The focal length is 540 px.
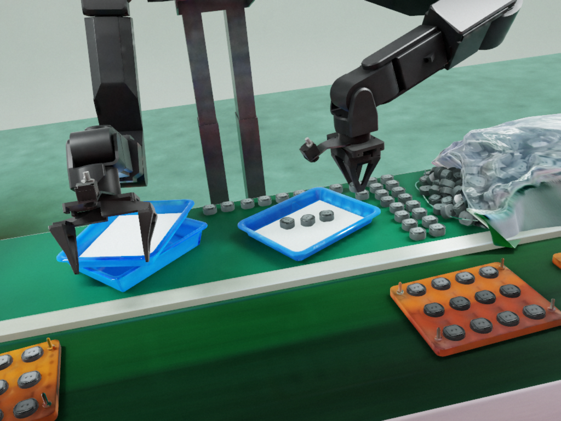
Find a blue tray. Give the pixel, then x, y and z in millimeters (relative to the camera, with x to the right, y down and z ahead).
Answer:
[306,199], at (52, -22, 1085)

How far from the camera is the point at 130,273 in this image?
84.7 cm

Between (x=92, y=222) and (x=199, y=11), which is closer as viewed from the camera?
(x=92, y=222)

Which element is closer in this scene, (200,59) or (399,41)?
(399,41)

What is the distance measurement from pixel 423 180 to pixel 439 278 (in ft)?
1.146

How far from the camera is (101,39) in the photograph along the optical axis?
1.009 metres

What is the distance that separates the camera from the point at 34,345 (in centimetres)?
76.2

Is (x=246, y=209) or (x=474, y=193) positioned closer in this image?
(x=474, y=193)

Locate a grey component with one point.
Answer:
(487, 296)

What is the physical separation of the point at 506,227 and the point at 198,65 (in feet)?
2.383

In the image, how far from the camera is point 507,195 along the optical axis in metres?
0.905

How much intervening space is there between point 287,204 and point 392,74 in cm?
31.4

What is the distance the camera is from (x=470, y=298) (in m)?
0.769

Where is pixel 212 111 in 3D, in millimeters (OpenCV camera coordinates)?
(-158, -229, 1250)

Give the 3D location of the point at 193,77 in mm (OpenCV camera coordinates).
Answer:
(-196, -299, 1208)

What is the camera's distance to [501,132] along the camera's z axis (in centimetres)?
100.6

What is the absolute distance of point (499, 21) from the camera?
0.957m

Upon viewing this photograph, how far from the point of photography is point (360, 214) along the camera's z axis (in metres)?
1.024

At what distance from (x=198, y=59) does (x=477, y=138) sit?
24.22 inches
